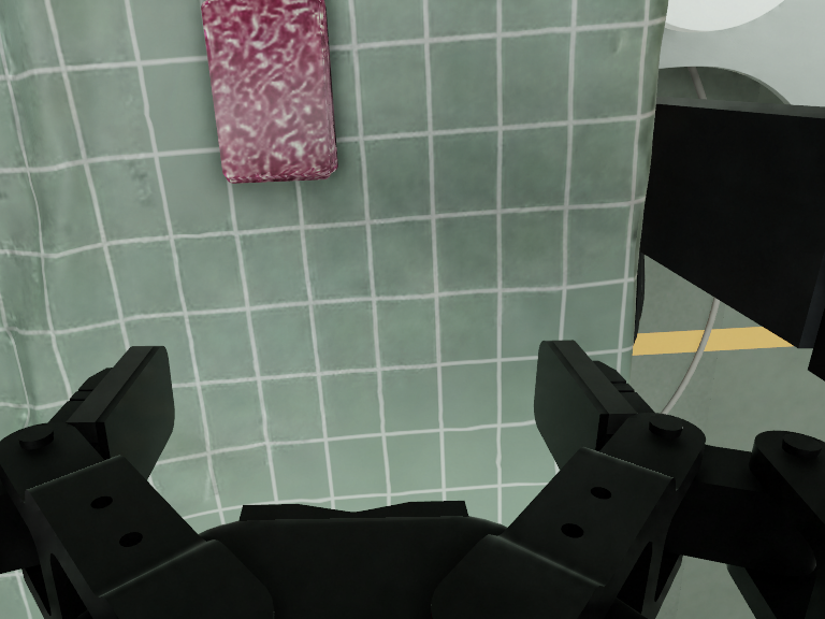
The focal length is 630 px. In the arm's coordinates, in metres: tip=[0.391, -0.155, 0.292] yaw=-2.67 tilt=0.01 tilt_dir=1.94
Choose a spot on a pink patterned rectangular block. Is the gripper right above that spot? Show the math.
Pink patterned rectangular block: pixel (280, 36)
Where the gripper would land: (355, 200)
Offset right in the image ~ -0.036 m
Offset up in the image ~ 0.086 m
Image right, in the arm's axes = (cos(yaw), sin(yaw)) = (cos(-2.67), sin(-2.67)) = (-0.891, -0.454)
Image up, in the arm's axes = (-sin(yaw), cos(yaw)) = (0.454, -0.891)
Move = offset right * image right + offset up * image up = -0.036 * (-0.891, -0.454) + 0.086 * (0.454, -0.891) = (0.071, -0.060) m
New position = tip + move = (0.391, -0.155) + (0.071, -0.060) = (0.462, -0.215) m
Length of the move = sqrt(0.071**2 + (-0.060)**2) = 0.093 m
Lined up (within 0.02 m)? 0.093 >= 0.02, so no
